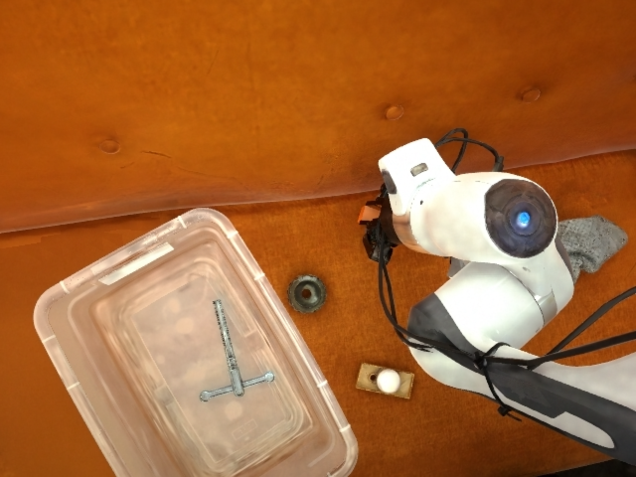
measured distance the spot at pixel (402,54) to the black ridged cylinder at (318,284) - 14.4 in
lens-to-spot at pixel (243,187) distance - 28.4 in
depth to the spot at pixel (0,371) - 29.9 in
the white ball at (384,380) distance from viewpoint - 31.1 in
dist the white ball at (384,380) to the spot at pixel (243,187) - 14.1 in
the clear plastic storage box at (267,433) depth - 31.1 in
